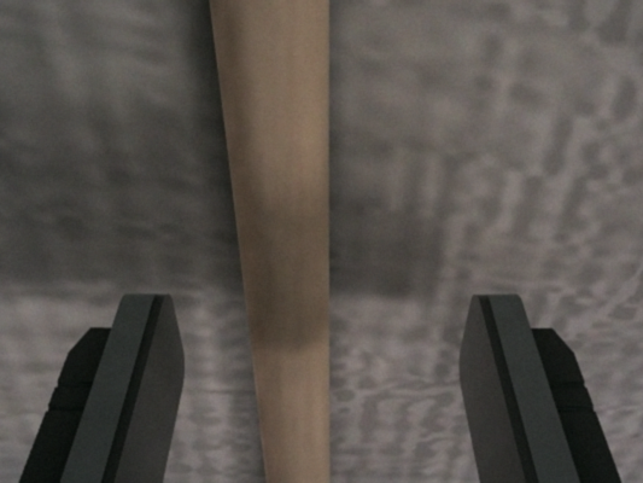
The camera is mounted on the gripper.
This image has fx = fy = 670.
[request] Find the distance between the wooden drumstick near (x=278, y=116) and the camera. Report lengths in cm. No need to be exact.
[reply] 9 centimeters
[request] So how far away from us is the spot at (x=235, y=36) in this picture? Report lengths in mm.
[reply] 79 millimeters
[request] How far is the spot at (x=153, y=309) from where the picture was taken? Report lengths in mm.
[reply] 103 millimeters
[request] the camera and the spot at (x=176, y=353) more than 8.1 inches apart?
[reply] no
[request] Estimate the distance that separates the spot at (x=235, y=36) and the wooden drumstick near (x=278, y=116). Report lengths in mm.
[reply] 11 millimeters
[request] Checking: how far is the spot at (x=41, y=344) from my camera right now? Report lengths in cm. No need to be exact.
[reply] 14 centimeters
